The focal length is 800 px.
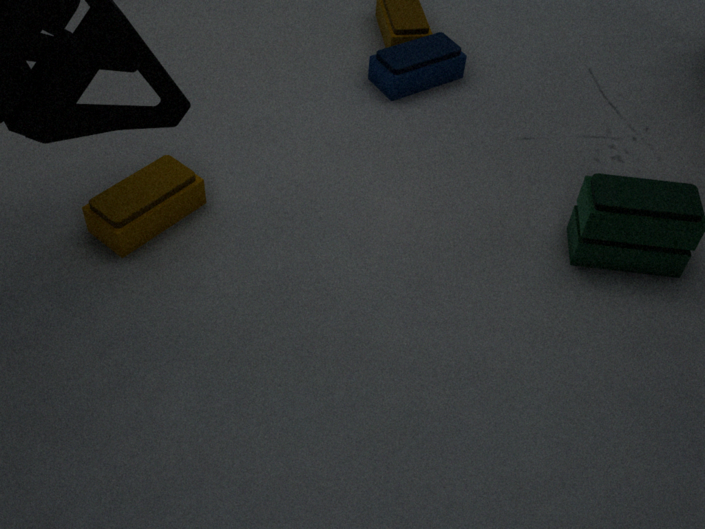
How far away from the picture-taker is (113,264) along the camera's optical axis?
44.9 cm

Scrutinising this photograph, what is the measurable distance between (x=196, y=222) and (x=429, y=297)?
0.477 feet

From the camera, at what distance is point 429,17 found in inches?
25.47

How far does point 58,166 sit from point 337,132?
0.592 feet

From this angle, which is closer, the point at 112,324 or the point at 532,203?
the point at 112,324

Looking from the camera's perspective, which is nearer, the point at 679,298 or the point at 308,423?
the point at 308,423

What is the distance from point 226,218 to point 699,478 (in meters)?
0.289

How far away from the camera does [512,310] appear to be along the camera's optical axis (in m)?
0.441

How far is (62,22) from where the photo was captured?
312 mm

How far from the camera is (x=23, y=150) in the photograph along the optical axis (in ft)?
1.676

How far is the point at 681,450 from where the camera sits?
38.7 cm

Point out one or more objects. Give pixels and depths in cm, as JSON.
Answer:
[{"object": "yellow brick", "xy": [131, 213], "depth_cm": 44.4}, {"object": "blue brick", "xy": [428, 63], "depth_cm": 56.5}]

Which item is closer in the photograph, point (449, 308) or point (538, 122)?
point (449, 308)

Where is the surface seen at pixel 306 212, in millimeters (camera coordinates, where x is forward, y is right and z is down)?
(486, -28, -32)

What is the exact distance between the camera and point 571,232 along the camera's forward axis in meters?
0.473

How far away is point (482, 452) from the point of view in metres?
0.381

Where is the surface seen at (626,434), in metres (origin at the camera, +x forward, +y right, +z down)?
(0.392, 0.134, 0.083)

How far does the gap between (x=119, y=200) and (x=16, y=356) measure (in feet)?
0.336
